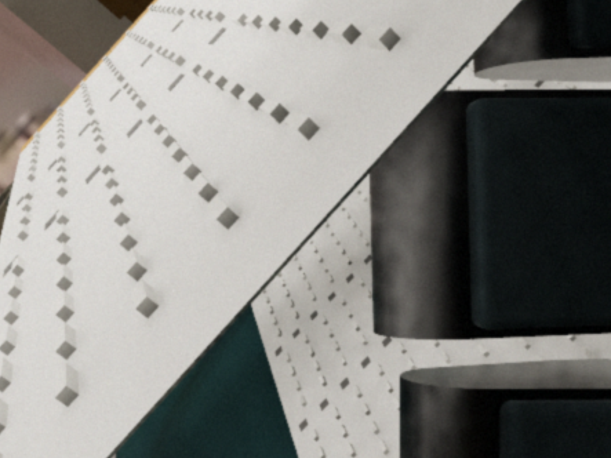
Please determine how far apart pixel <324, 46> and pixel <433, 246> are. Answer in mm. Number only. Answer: 23
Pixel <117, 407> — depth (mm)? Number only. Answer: 64
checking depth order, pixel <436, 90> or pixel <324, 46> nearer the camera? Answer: pixel <436, 90>
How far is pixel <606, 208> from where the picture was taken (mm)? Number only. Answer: 85
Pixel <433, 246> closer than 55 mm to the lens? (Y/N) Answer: N
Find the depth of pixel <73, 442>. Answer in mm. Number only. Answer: 66
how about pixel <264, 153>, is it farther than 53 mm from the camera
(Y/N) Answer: Y
